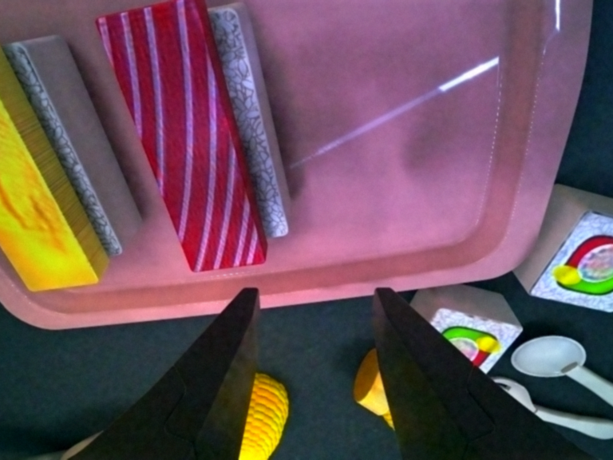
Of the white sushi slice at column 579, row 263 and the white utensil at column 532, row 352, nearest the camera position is the white sushi slice.
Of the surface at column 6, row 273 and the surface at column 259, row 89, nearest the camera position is the surface at column 259, row 89.
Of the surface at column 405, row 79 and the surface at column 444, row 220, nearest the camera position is the surface at column 405, row 79.
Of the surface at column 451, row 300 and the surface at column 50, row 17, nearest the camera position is the surface at column 50, row 17.
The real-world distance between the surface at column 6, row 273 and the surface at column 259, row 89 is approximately 13 centimetres.
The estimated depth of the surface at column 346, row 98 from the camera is 13 centimetres.
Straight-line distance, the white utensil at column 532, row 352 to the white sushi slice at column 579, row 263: 7 centimetres.
